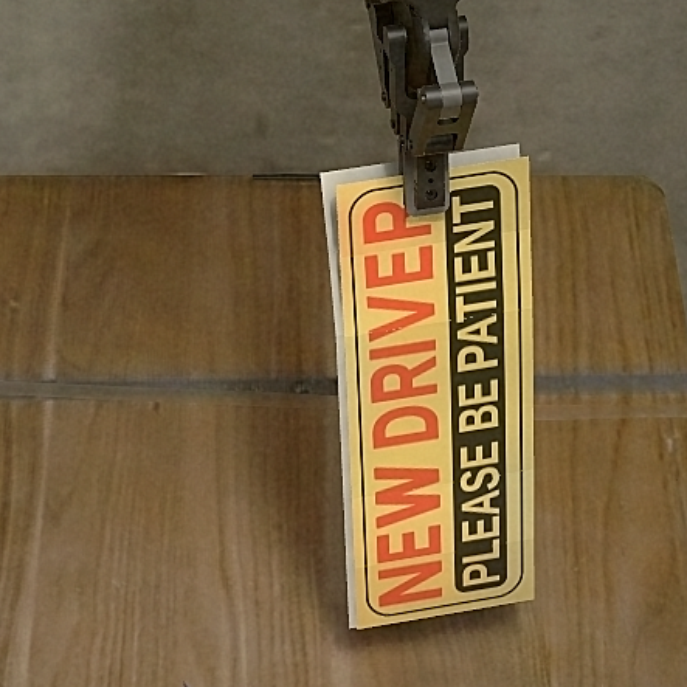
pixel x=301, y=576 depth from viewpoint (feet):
6
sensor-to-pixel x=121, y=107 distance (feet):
7
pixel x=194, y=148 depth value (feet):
7
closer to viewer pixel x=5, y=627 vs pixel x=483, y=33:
pixel x=5, y=627
